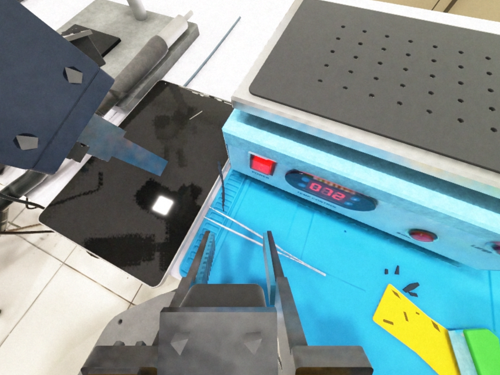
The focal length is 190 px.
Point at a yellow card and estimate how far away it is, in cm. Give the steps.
Location: (418, 338)
Edge pixels: (415, 352), (439, 324)
Apparent size = √((439 - 415)² + (352 - 324)²) = 37 px
Actual size ≈ 3.3 cm
Depth = focal length × actual size / apparent size = 190 × 3.3 / 37 = 16.9 cm
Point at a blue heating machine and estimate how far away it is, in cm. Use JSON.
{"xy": [410, 149], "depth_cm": 11.3}
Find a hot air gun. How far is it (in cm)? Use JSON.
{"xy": [157, 44], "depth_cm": 28.4}
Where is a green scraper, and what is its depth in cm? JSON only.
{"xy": [470, 353], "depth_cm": 15.5}
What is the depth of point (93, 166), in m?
0.24
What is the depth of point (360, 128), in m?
0.12
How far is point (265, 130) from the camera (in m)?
0.15
